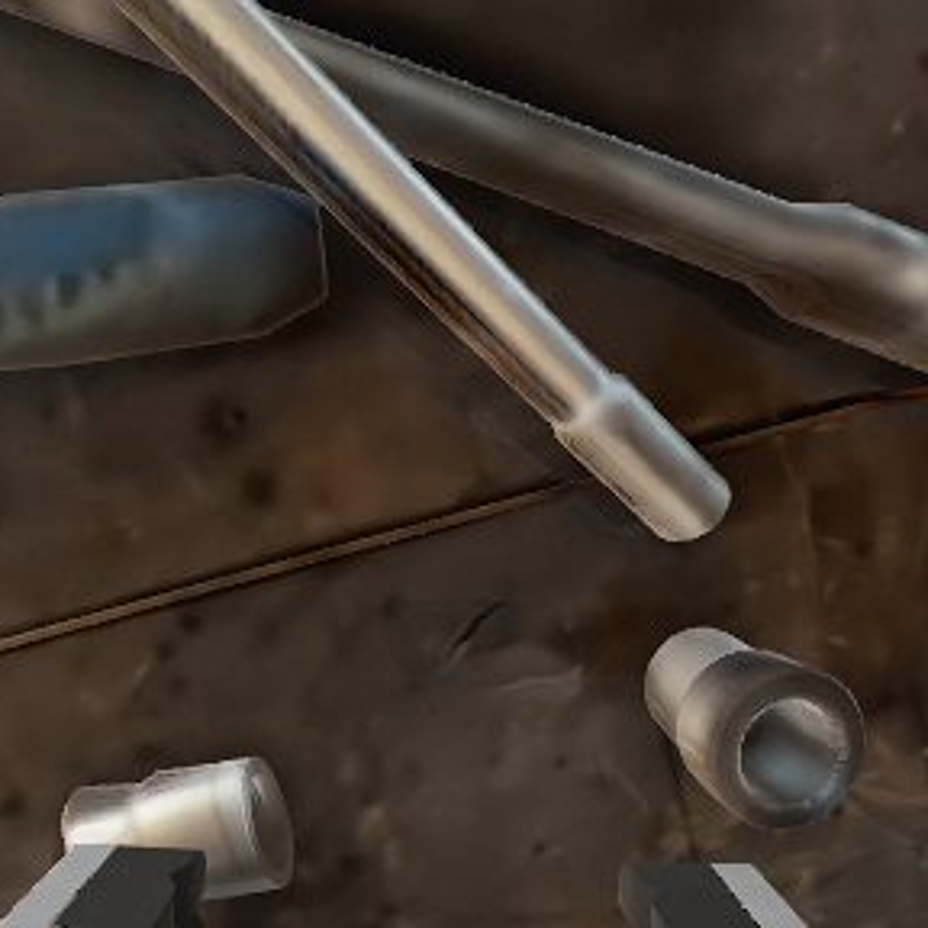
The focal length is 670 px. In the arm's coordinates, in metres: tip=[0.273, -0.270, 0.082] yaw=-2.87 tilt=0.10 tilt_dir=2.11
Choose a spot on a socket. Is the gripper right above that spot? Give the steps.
Socket: pixel (758, 749)
Going straight down, the gripper lands at: (405, 673)
Error right in the image ≈ 0.076 m
Error up in the image ≈ -0.009 m
Image right, in the arm's axes = (cos(yaw), sin(yaw)) = (cos(-2.87), sin(-2.87)) = (-0.963, -0.268)
Image up, in the arm's axes = (-sin(yaw), cos(yaw)) = (0.268, -0.963)
Move = error right × image right + error up × image up = 0.076 × (-0.963, -0.268) + (-0.009) × (0.268, -0.963) = (-0.076, -0.012) m
Target = tip + move = (0.273, -0.270) + (-0.076, -0.012) = (0.197, -0.282) m
Distance to move = √((-0.076)² + (-0.012)²) = 0.077 m
Lined up (within 0.02 m)? 0.077 ≥ 0.02, so no
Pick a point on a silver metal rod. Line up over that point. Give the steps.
Silver metal rod: pixel (307, 98)
Going straight down, the gripper lands at: (405, 673)
Error right in the image ≈ -0.019 m
Error up in the image ≈ 0.107 m
Image right, in the arm's axes = (cos(yaw), sin(yaw)) = (cos(-2.87), sin(-2.87)) = (-0.963, -0.268)
Image up, in the arm's axes = (-sin(yaw), cos(yaw)) = (0.268, -0.963)
Move = error right × image right + error up × image up = -0.019 × (-0.963, -0.268) + 0.107 × (0.268, -0.963) = (0.047, -0.098) m
Target = tip + move = (0.273, -0.270) + (0.047, -0.098) = (0.320, -0.368) m
Distance to move = √(0.047² + (-0.098)²) = 0.109 m
Lined up before the move (within 0.02 m)? 0.109 ≥ 0.02, so no
